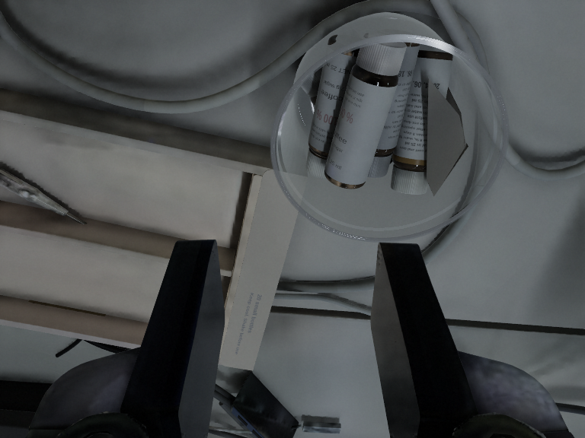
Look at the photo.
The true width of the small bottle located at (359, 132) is 0.02 m.
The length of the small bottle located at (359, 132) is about 0.06 m.
